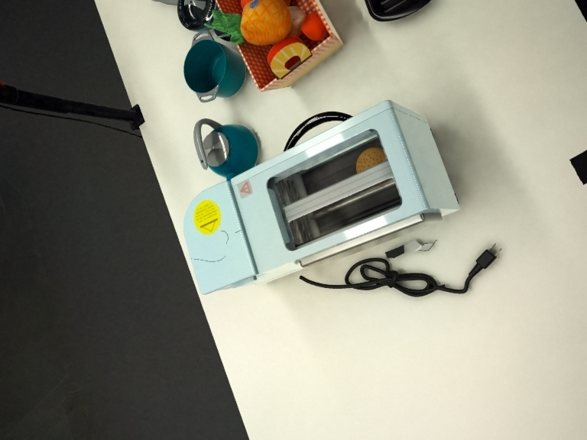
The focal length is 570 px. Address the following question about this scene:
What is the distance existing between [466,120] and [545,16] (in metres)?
0.201

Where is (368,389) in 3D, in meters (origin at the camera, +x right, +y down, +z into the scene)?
(0.144, 0.324, 1.093)

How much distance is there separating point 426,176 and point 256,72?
0.424 meters

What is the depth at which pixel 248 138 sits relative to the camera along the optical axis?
118.9 cm

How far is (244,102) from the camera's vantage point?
1231mm

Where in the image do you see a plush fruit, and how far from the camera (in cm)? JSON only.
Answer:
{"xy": [253, 24], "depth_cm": 104.0}

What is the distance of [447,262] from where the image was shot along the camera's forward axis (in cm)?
101.2

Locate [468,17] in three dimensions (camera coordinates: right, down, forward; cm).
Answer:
(30.2, -35.1, 98.7)

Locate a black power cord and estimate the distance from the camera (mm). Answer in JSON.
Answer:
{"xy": [483, 258], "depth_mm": 961}

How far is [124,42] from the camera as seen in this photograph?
4.640 feet

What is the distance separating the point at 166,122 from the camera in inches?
53.05

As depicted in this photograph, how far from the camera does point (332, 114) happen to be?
916 mm

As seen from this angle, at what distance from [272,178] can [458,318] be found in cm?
40.8

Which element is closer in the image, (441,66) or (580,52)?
(580,52)

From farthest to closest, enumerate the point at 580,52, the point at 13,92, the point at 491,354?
the point at 13,92
the point at 491,354
the point at 580,52

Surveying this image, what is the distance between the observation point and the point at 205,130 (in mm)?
1288

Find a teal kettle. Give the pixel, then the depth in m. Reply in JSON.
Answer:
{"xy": [242, 163], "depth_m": 1.182}

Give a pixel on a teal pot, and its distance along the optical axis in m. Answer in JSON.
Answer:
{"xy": [227, 71], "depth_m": 1.160}

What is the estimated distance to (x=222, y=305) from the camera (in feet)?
4.170

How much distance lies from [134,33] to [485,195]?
3.051ft
